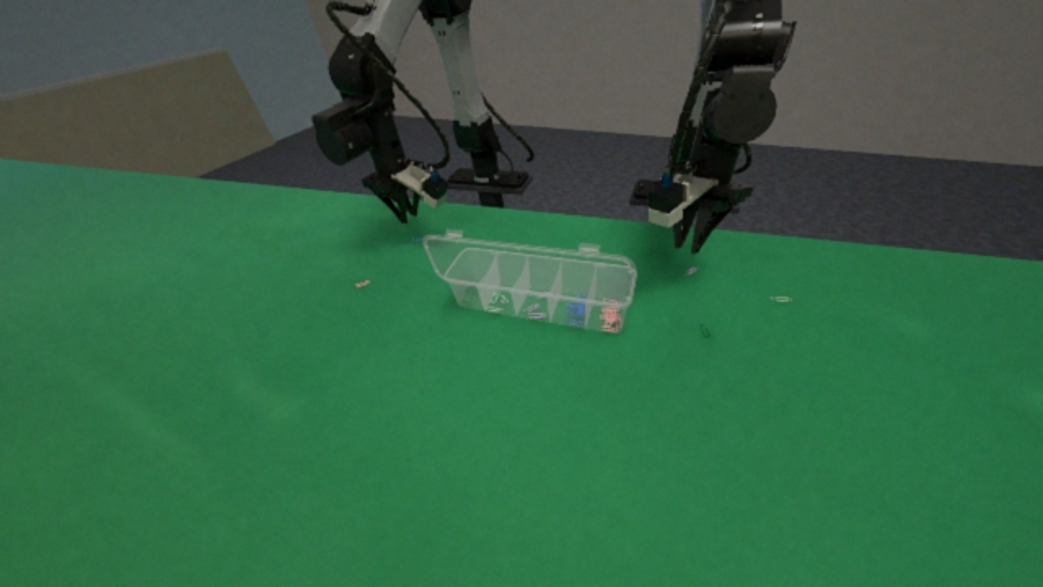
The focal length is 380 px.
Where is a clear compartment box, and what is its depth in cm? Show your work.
Location: (605, 299)
Edge pixels: (428, 257), (633, 293)
Apparent size = √((633 - 428)² + (293 - 257)²) = 208 px
Physical size ≈ 27.8 cm
Distance from the camera = focal length × physical size / apparent size = 380 × 27.8 / 208 = 50.8 cm
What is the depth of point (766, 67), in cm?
36.7
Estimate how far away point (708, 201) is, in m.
0.480
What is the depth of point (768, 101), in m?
0.375
